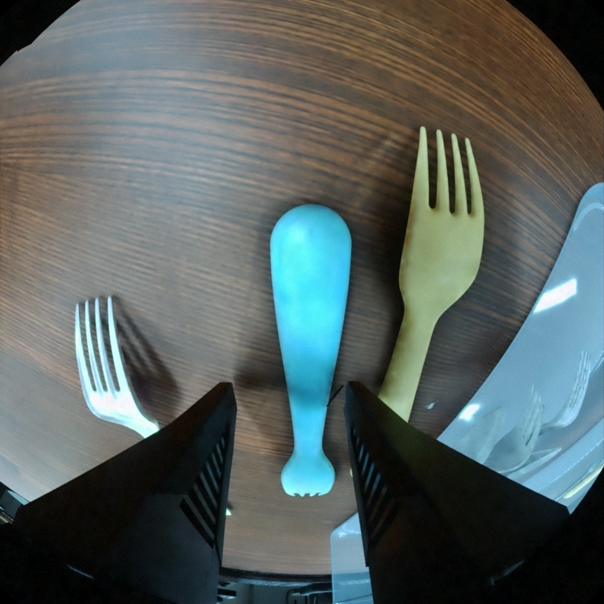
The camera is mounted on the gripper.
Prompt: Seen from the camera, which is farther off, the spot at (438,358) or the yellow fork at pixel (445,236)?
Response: It's the spot at (438,358).

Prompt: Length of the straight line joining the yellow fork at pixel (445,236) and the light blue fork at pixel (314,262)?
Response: That's roughly 1.4 inches.

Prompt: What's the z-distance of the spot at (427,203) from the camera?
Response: The camera is 2.6 inches from the spot at (427,203).

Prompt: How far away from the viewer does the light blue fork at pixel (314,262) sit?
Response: I'd say 2.9 inches.

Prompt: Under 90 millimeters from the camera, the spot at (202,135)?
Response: yes

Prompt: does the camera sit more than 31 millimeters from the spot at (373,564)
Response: yes

